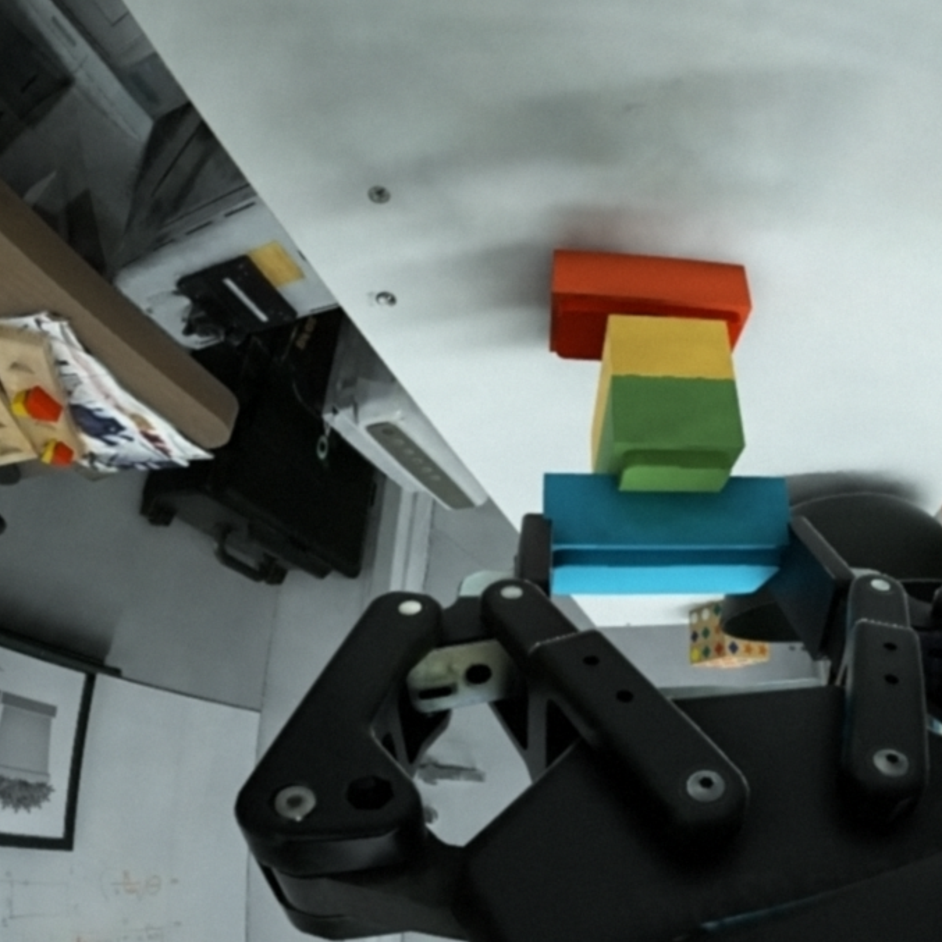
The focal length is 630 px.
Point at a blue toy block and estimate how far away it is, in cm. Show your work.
Location: (706, 544)
Opposite edges: (552, 534), (788, 534)
Apparent size = 788 - 552 = 236 px
Real size ~ 6.0 cm
Depth = focal length * real size / apparent size = 630 * 6.0 / 236 = 16.0 cm
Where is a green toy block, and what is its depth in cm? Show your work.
Location: (700, 444)
Opposite edges: (668, 490), (672, 377)
Apparent size = sqrt((672 - 668)**2 + (490 - 377)**2) = 113 px
Real size ~ 2.8 cm
Depth = focal length * real size / apparent size = 630 * 2.8 / 113 = 15.6 cm
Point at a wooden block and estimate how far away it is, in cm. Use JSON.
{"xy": [21, 356], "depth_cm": 33.3}
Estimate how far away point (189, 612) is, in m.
1.12
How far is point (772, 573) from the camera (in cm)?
15.8
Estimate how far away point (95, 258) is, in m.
0.57
